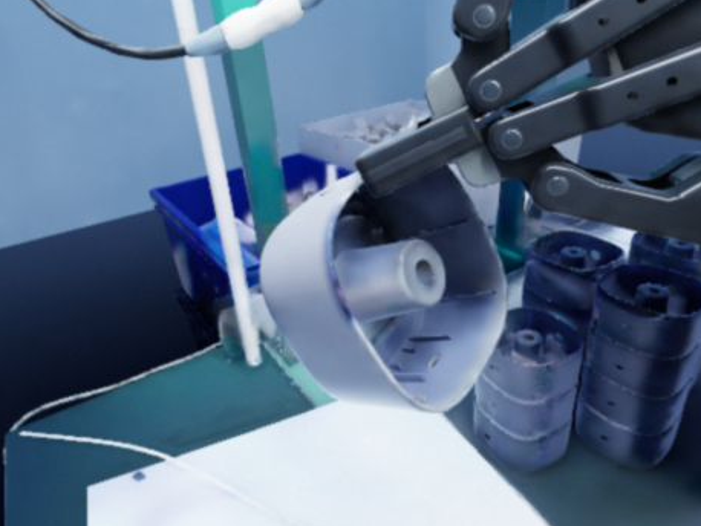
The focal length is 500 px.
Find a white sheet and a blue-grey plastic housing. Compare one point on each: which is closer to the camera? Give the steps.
White sheet: pixel (297, 468), depth ≈ 48.4 cm
Blue-grey plastic housing: pixel (394, 312), depth ≈ 17.6 cm
Comparison: 17.6 < 48.4
Closer to the camera: blue-grey plastic housing
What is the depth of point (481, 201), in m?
1.001
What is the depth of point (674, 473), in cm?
45.7
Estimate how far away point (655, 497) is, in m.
0.437
